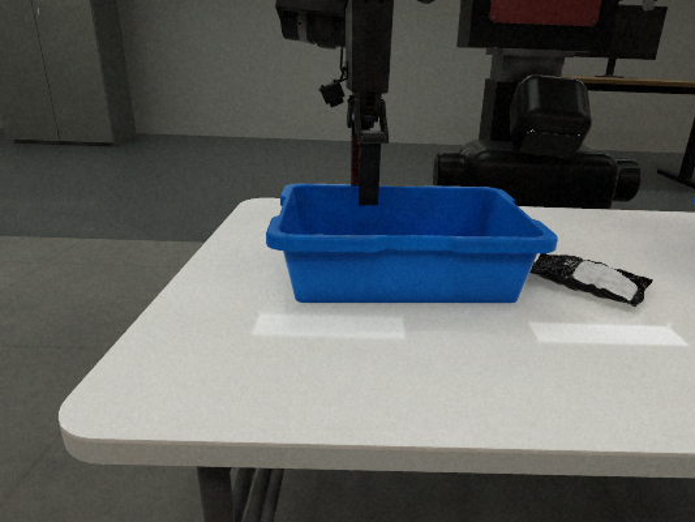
Q1. For my depth test, please say which of the black packet @ (x=554, y=265) and the blue bin @ (x=390, y=236) is the farther object.
A1. black packet

Q2. Estimate the camera's range to the point at (x=73, y=384). Give it in mm. Just the number.
A2. 1337

Q3. Work out whether the point at (x=194, y=249) or the point at (x=372, y=243) is the more distant one.
A3. point at (x=194, y=249)

Q4. Tell me the distance from the viewpoint to the point at (x=462, y=500). Give it in mm. Just the number.
A4. 988

Q5. Given the point at (x=344, y=227) and the point at (x=599, y=18), return the one closer to the camera.
A5. point at (x=344, y=227)

Q6. Could you check if the point at (x=436, y=260) is closer to the camera than 290 millimetres? Answer yes or no.
A6. no

Q7. What is the direct line distance between the blue bin @ (x=390, y=236) and the black packet @ (x=554, y=265)? Give it in mm. Just the number.
A7. 242

